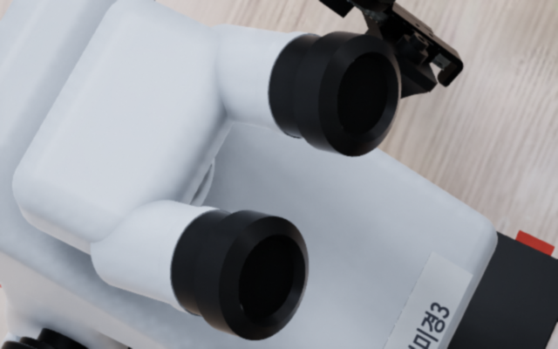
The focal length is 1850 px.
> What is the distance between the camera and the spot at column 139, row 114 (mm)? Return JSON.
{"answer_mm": 544}
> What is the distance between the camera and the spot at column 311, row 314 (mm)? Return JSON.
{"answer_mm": 610}
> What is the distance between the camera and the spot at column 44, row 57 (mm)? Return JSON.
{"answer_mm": 591}
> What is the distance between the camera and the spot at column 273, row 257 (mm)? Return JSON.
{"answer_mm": 512}
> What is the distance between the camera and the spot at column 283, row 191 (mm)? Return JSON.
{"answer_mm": 611}
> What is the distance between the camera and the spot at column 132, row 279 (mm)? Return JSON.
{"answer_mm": 532}
